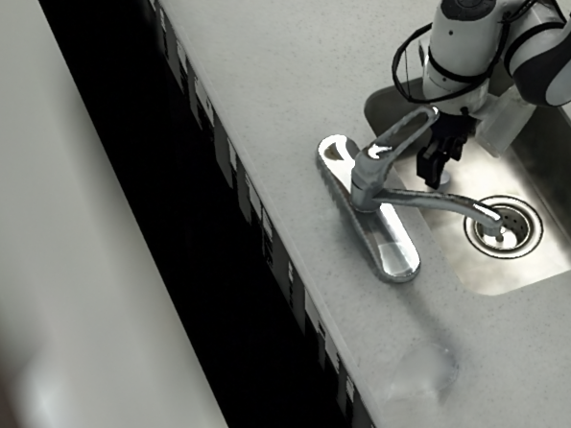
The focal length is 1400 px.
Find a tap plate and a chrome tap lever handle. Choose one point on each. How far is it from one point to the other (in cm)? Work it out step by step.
Tap plate: at (377, 227), depth ≈ 181.9 cm
Chrome tap lever handle: at (363, 175), depth ≈ 177.7 cm
Gap across the image ≈ 6.7 cm
Depth gap = 181.9 - 177.7 = 4.2 cm
Straight-line distance = √(gap across the image² + depth gap²) = √(6.7² + 4.2²) = 7.9 cm
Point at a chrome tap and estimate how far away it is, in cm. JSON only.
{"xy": [367, 202], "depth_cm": 181.5}
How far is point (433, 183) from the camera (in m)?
2.029
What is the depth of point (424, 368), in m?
1.724
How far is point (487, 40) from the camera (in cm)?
178.0
